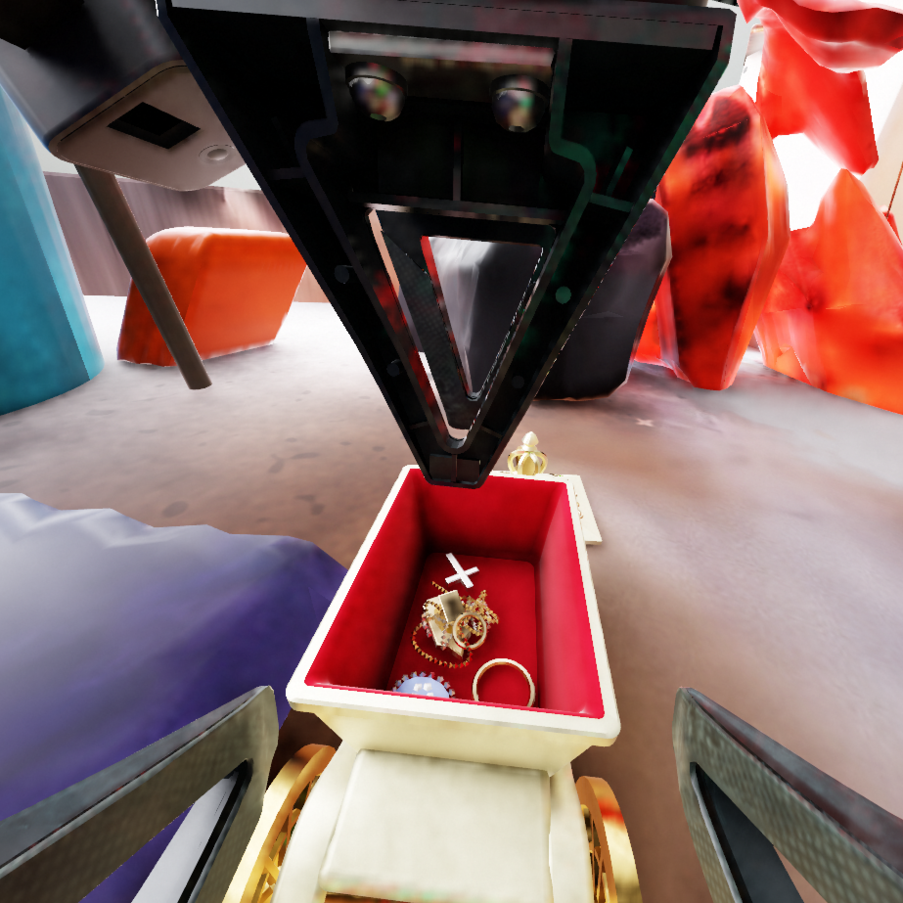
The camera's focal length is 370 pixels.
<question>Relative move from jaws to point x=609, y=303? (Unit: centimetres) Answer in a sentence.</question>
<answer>Getting the fingertips onto point x=609, y=303 requires moving 12.1 cm right, 14.8 cm up and 32.6 cm forward.</answer>
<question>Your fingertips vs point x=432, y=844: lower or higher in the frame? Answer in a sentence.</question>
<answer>In the frame, the fingertips appear higher than point x=432, y=844.</answer>
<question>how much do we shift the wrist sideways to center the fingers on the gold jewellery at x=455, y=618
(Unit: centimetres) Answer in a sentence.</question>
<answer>The horizontal offset in the image from the tool tip to the gold jewellery at x=455, y=618 is 0.8 cm left.</answer>
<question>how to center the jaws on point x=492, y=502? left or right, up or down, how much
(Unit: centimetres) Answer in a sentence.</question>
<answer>Centering the claw on point x=492, y=502 means moving it 0.4 cm right and 2.2 cm up.</answer>
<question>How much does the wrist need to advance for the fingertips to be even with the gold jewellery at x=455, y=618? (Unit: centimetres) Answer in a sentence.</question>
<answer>The forward distance from the fingertips along the gripper's axis to the gold jewellery at x=455, y=618 is 4.3 cm.</answer>
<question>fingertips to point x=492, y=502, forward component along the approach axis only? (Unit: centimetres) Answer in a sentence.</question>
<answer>The fingertips would come level with point x=492, y=502 after a forward move of 7.8 cm.</answer>
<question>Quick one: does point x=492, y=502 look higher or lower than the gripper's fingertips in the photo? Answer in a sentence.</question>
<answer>In the photo, point x=492, y=502 appears higher than the gripper's fingertips.</answer>
